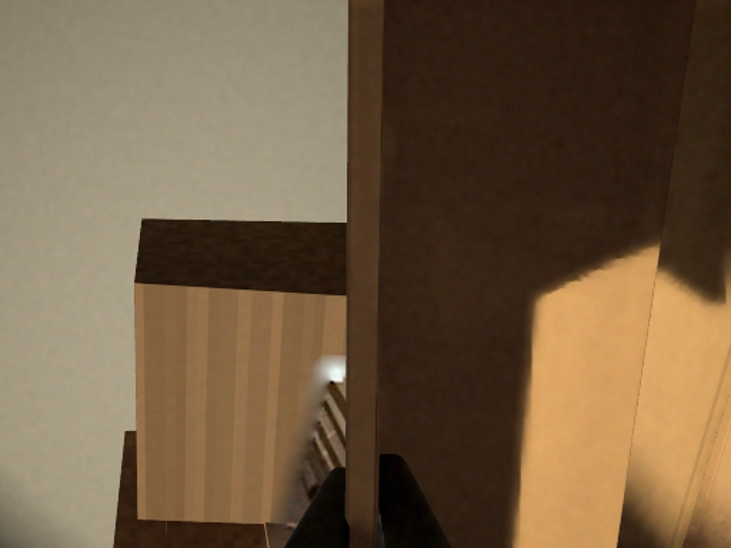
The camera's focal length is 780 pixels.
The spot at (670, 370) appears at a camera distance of 24.3 cm.
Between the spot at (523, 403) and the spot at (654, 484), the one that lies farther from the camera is the spot at (654, 484).
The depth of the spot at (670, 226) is 23.2 cm.
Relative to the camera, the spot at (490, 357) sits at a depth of 12.9 cm.
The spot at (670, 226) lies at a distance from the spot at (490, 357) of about 12.7 cm.
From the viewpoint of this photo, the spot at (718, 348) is 23.4 cm away.
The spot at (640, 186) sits 11.9 cm from the camera.
